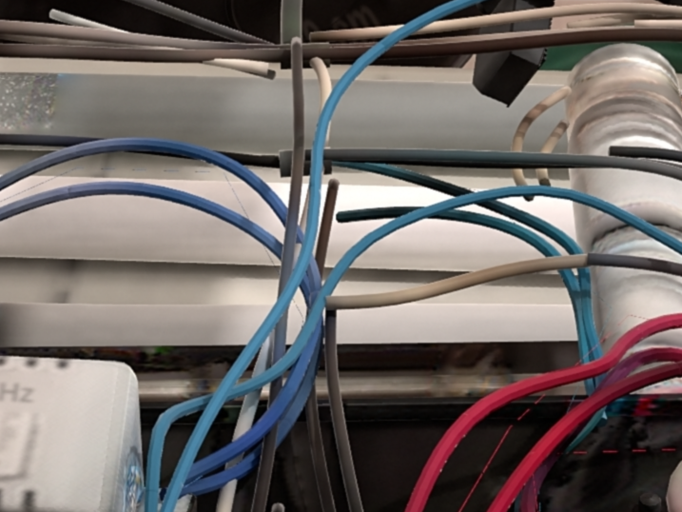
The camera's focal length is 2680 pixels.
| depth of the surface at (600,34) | 50.3 cm |
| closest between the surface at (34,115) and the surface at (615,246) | The surface at (615,246) |
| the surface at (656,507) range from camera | 41.3 cm |
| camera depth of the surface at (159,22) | 173.6 cm |
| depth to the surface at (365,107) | 86.8 cm |
